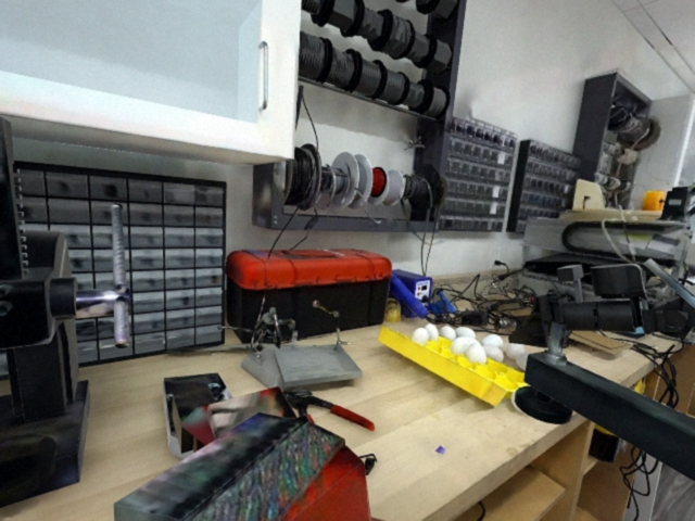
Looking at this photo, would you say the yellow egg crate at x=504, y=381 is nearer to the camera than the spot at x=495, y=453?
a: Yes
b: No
b
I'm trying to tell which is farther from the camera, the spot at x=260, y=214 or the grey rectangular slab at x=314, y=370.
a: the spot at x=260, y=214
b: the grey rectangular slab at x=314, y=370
a
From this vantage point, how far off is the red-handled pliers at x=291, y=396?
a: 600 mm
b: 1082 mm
a
